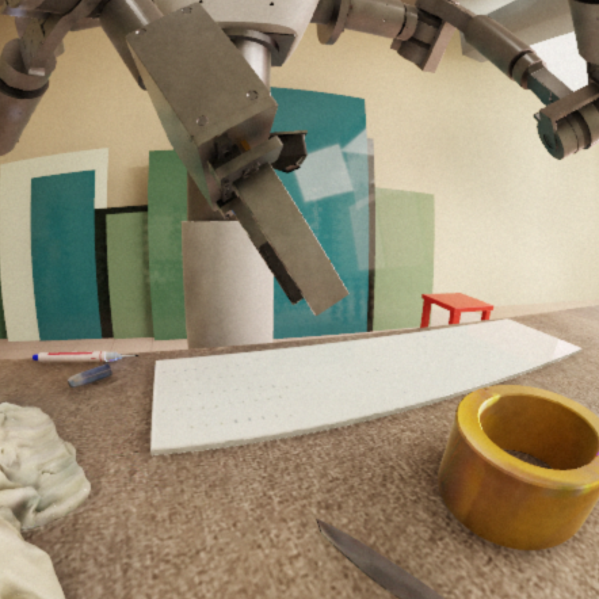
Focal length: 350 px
From the look of it, the blue marker cap seen at (103, 373) is 277 mm from the camera.
The Euclidean distance from pixel (552, 506) to the yellow roll seen at (502, 420) measures 89 mm.
The nearer to the camera, of the white board seen at (377, 382) and the yellow roll seen at (502, 420), is the yellow roll.
The camera is separated from pixel (347, 592) by 109 mm.
The camera is separated from pixel (81, 527) by 125 mm.
The distance separating pixel (81, 527) and the blue marker cap seen at (103, 373) is roughly 174 mm.
